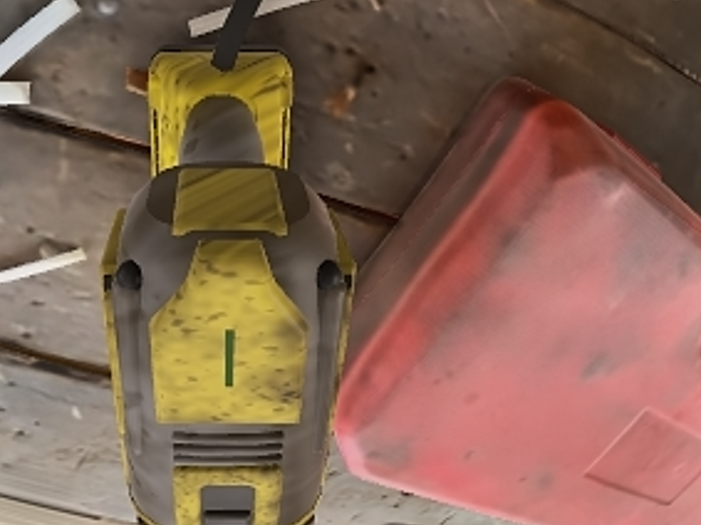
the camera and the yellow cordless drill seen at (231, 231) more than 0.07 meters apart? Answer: yes
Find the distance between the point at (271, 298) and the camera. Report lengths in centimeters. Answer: 11.4 centimeters
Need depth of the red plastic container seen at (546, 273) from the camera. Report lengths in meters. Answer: 0.301 meters
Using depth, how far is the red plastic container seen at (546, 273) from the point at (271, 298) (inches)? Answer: 8.5 inches
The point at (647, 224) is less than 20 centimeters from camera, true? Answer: no
